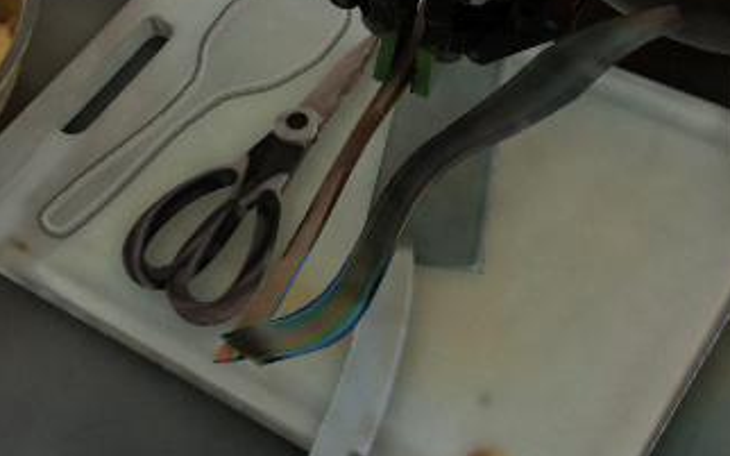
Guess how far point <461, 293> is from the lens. 497 millimetres
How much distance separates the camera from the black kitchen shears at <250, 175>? 525 millimetres
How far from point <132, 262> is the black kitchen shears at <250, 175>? 70 millimetres
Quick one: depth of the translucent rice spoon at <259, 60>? 576 millimetres
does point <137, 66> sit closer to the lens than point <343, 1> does no
